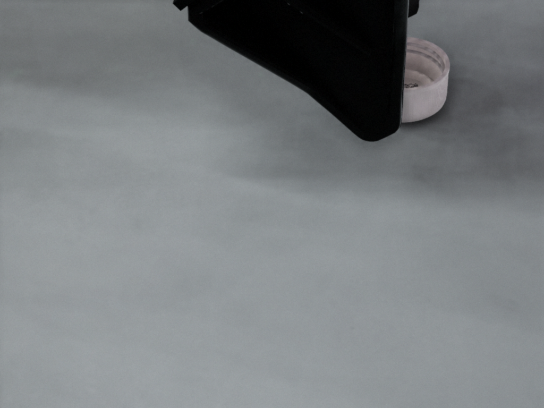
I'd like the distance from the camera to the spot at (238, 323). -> 36.2 cm.
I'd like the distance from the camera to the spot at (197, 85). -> 44.6 cm.
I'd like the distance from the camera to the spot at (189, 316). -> 36.5 cm.
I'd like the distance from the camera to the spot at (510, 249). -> 38.0 cm.
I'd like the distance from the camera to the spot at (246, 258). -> 38.1 cm.
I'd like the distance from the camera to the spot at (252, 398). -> 34.2 cm.
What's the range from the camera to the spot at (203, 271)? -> 37.8 cm.
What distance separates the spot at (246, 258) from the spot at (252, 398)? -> 5.2 cm.
